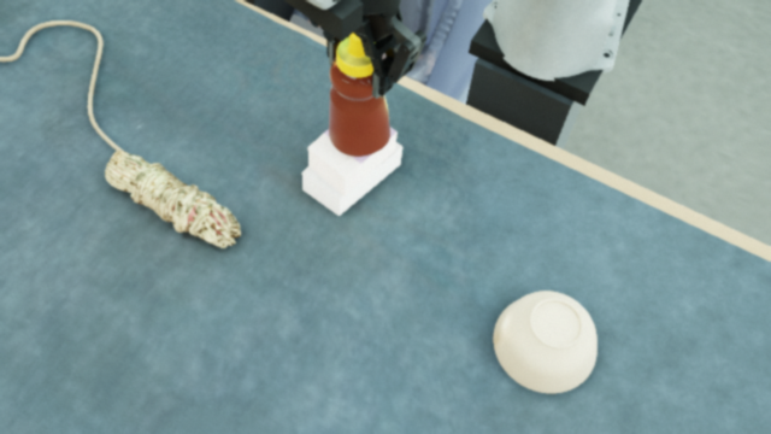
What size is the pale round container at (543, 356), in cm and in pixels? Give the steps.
True size ≈ 10.8 cm
Opposite edges: (493, 341), (597, 341)
Apparent size = 597 - 493 = 104 px
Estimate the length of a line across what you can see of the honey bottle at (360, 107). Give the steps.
True size ≈ 6.2 cm
Opposite edges: (329, 107), (387, 107)
Apparent size = 387 - 329 = 58 px
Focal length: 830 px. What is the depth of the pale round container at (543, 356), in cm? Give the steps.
Depth = focal length * true size / apparent size = 830 * 10.8 / 104 = 86.2 cm
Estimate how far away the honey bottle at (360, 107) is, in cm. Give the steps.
Depth = focal length * true size / apparent size = 830 * 6.2 / 58 = 88.7 cm
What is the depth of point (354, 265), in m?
0.942
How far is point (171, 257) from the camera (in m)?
0.934
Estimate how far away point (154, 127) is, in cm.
102.4
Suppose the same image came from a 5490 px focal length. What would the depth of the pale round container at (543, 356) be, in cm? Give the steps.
Depth = focal length * true size / apparent size = 5490 * 10.8 / 104 = 570.1 cm
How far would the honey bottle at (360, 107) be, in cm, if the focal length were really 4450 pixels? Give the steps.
Depth = focal length * true size / apparent size = 4450 * 6.2 / 58 = 475.7 cm
